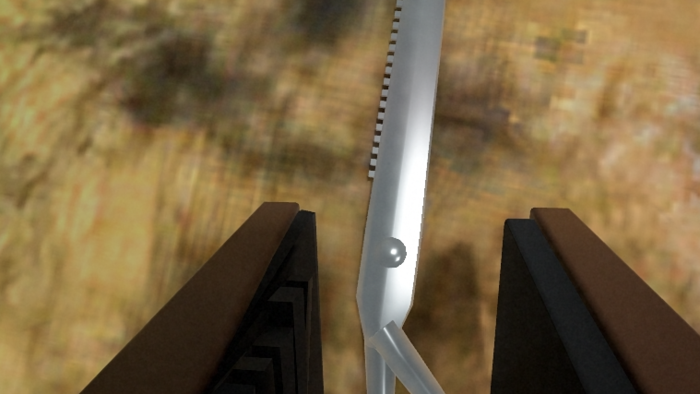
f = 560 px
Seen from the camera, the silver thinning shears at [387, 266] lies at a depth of 8.9 centimeters.
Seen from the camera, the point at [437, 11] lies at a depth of 9.5 centimeters.
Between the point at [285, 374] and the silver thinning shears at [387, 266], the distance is 4.9 centimeters.
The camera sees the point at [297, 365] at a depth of 4.5 centimeters.
